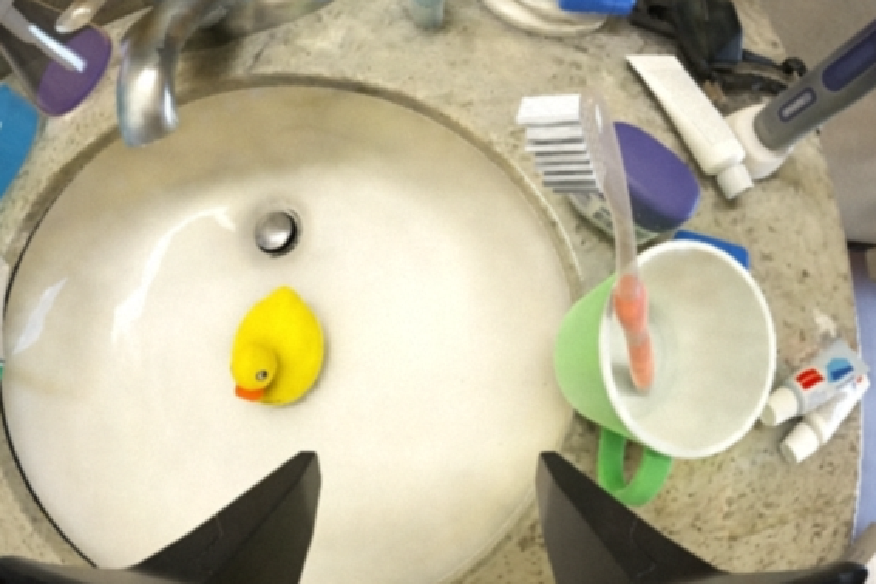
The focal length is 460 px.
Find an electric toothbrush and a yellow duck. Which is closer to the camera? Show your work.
Electric toothbrush: pixel (791, 105), depth: about 17.1 cm
Yellow duck: pixel (278, 357), depth: about 32.1 cm
Compare the depths: 17.1 < 32.1
Closer: electric toothbrush
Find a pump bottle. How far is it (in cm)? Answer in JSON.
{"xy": [61, 61], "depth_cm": 19.2}
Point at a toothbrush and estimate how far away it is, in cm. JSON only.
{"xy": [580, 130], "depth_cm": 6.9}
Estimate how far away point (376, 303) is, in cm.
36.3
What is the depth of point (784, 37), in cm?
29.8
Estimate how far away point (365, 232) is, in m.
0.373
